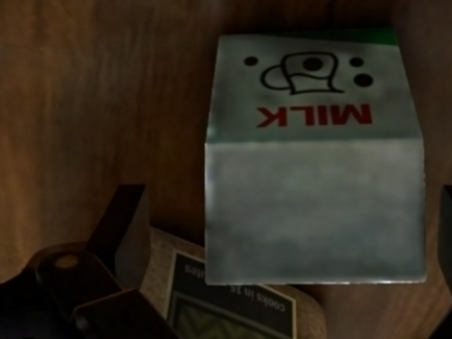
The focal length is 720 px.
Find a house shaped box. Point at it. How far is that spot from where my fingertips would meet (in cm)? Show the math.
Where the fingertips would meet: pixel (293, 206), depth: about 19.1 cm
House shaped box: pixel (311, 131), depth: about 17.2 cm
Forward = object depth - fingertip depth = 17.2 - 19.1 = -1.9 cm
Right of the fingertips: about 0.4 cm
Down from the fingertips: about -2.0 cm
Straight-line distance = sqrt(forward^2 + right^2 + down^2) = sqrt((-1.9)^2 + 0.4^2 + (-2.0)^2) = 2.8 cm
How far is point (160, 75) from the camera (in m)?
0.223
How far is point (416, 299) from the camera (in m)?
0.287
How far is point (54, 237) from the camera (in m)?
0.266
